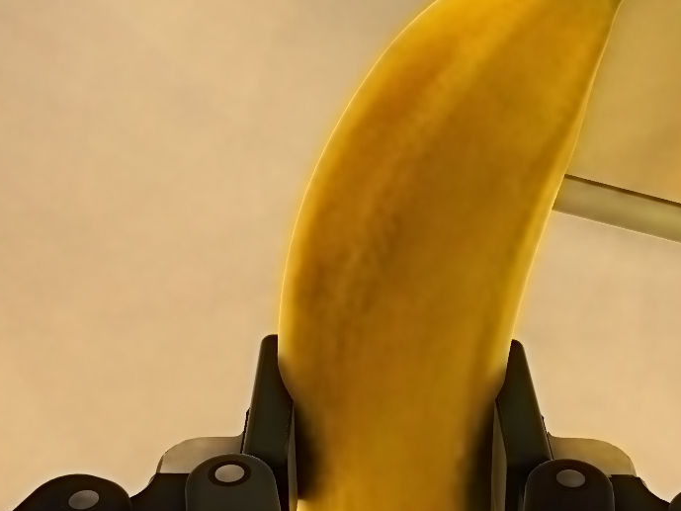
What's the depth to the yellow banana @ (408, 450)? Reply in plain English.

Approximately 6.6 inches.

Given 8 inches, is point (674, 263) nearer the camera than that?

No.

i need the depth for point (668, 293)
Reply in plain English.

Estimated at 12.3 inches.

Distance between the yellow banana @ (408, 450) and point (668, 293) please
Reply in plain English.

About 6.5 inches apart.

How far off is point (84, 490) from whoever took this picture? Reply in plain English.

I'd estimate 5.9 inches.

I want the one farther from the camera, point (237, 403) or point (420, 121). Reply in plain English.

point (237, 403)

